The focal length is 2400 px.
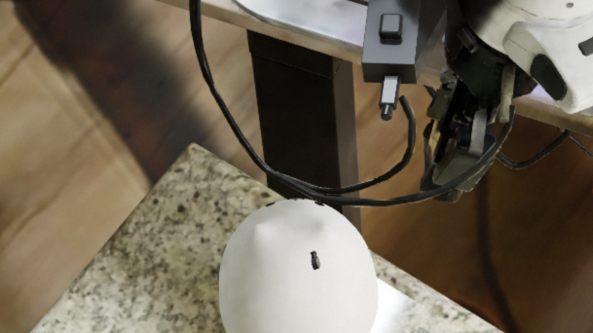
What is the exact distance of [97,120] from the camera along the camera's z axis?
2960 mm

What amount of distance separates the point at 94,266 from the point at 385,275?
0.751 ft

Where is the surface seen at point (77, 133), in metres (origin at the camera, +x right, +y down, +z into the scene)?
(-0.269, -0.040, 2.951)

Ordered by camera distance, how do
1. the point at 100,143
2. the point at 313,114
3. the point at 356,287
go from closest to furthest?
the point at 356,287
the point at 313,114
the point at 100,143

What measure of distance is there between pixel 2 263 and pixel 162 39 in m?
0.36

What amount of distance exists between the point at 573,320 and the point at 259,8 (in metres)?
0.97

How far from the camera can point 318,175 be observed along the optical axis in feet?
7.70

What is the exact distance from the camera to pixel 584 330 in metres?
2.79

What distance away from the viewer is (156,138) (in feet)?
9.65

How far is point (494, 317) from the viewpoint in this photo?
9.188 feet

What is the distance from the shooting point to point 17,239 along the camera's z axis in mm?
2883

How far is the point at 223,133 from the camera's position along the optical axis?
294.1 cm

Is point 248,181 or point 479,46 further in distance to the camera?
point 248,181

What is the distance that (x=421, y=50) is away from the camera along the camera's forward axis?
153.7cm

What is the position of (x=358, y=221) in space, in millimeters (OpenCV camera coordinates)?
(65, 57, 2495)

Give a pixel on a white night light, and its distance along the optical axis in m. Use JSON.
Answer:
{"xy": [257, 264], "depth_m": 1.742}

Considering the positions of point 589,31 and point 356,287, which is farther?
point 356,287

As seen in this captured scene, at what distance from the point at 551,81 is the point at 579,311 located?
50.83 inches
